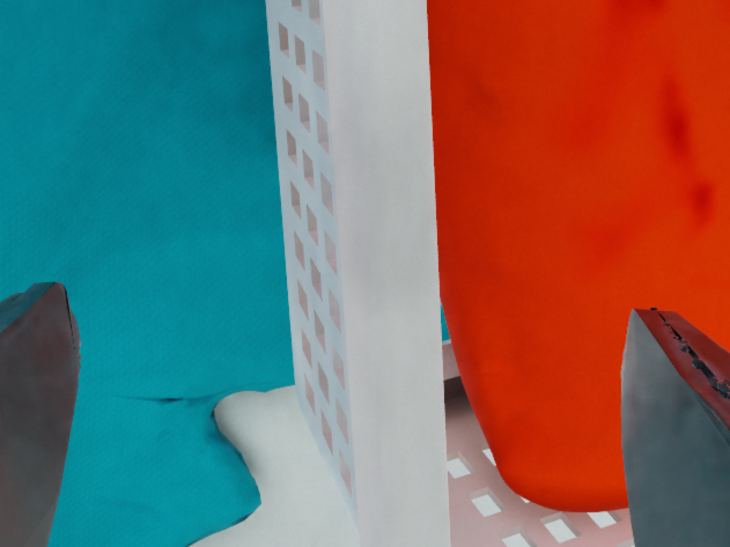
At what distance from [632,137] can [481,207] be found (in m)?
0.031

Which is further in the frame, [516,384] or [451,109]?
[516,384]

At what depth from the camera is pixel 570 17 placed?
0.769ft

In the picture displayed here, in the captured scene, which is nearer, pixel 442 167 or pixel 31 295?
pixel 31 295

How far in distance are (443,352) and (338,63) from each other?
15.6 centimetres

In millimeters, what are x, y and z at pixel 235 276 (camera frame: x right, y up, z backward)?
(-37, -1, -403)

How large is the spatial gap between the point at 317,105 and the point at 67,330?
0.324 feet

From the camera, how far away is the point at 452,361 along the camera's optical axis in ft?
1.060

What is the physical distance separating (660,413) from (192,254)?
0.920 ft

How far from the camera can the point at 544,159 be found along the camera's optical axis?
0.810ft

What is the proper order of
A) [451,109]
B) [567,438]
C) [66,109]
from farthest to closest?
[66,109], [567,438], [451,109]

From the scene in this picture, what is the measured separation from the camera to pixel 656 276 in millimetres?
265

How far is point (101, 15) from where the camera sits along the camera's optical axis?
36.4 cm

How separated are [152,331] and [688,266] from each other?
0.178 metres

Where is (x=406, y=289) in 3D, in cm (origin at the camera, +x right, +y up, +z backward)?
(0.5, -0.2, -18.3)

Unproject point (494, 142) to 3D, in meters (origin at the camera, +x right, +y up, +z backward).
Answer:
(0.023, 0.023, -0.246)

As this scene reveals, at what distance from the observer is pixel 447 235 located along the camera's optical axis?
269mm

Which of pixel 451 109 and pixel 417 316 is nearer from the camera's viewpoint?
pixel 417 316

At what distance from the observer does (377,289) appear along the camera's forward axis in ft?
0.597

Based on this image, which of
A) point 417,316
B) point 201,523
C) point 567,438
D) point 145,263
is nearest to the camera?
point 417,316

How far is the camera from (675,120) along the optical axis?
0.249 metres

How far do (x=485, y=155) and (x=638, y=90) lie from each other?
0.096ft

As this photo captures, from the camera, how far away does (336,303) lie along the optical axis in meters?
0.252
